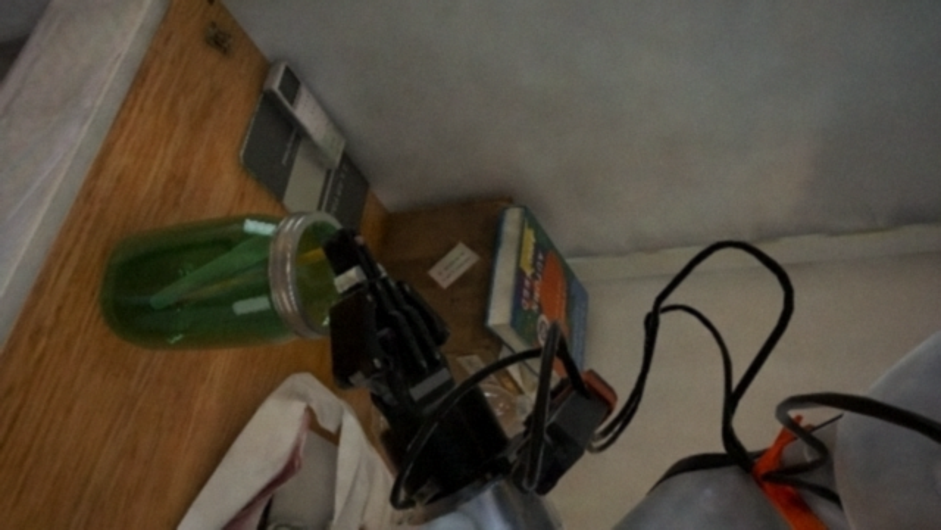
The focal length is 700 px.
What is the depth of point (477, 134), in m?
0.80
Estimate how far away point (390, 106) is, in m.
0.77
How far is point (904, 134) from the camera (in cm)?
72.8
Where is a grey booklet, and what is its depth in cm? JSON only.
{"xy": [303, 178], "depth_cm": 76.1}
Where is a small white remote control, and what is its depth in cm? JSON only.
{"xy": [310, 114], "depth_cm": 76.0}
